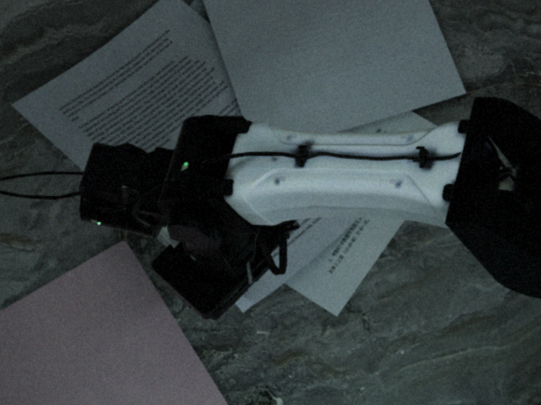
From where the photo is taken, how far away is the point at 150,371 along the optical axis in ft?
4.77

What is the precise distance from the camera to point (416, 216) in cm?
109.0

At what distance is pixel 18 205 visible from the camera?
152.3 centimetres

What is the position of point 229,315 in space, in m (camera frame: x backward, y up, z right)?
(-1.474, -0.103, -0.037)

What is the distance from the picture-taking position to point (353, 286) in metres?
1.48

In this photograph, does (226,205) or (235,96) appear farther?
(235,96)

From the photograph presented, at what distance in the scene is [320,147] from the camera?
1.11 metres

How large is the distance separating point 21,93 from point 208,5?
200 millimetres

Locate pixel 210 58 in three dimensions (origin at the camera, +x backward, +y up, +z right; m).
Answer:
(-1.562, 0.139, -0.057)

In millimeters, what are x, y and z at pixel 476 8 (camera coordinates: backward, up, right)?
(-1582, 189, 200)

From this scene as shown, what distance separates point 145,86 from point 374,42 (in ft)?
0.74

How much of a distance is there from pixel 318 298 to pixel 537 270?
1.425 ft

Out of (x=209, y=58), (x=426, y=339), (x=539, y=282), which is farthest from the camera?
(x=209, y=58)

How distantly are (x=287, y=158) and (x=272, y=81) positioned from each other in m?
0.44

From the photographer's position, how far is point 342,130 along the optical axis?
1531 millimetres

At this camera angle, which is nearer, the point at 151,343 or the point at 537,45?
the point at 151,343

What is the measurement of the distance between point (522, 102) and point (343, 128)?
0.17m

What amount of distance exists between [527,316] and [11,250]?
0.48 m

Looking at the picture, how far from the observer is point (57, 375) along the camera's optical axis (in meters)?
1.46

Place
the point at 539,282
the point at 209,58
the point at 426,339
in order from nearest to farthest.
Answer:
the point at 539,282
the point at 426,339
the point at 209,58

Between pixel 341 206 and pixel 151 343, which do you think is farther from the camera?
pixel 151 343

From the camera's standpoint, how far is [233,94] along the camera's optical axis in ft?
5.07

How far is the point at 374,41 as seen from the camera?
5.144 ft
